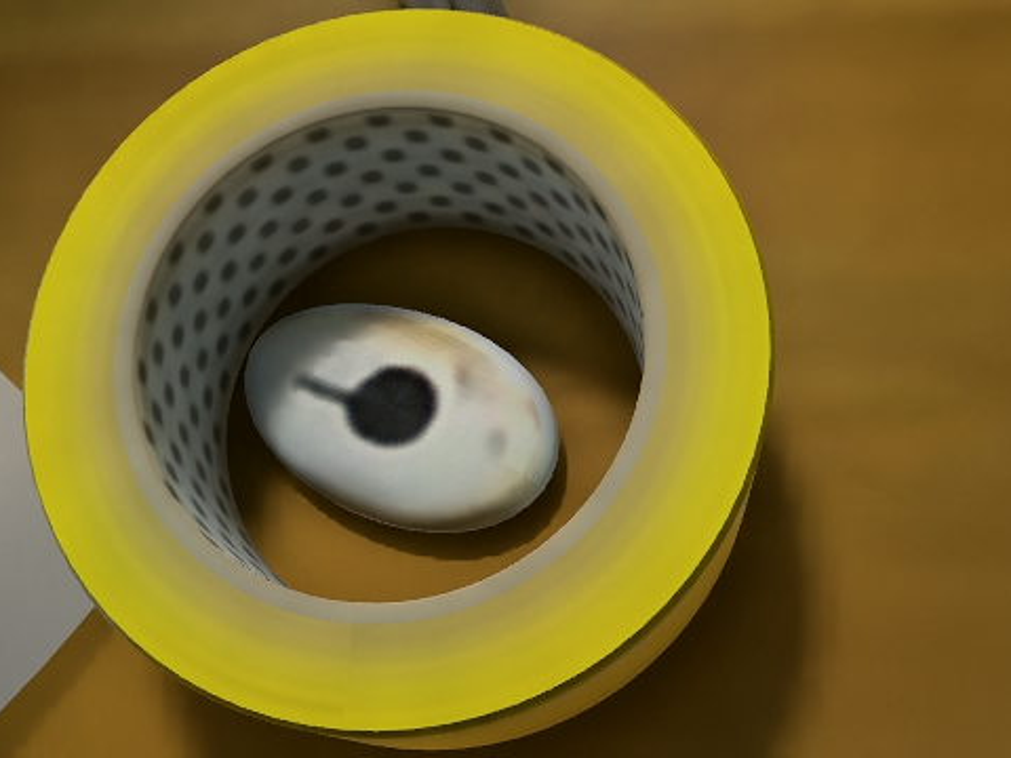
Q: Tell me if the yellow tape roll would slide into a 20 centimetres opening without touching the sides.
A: yes
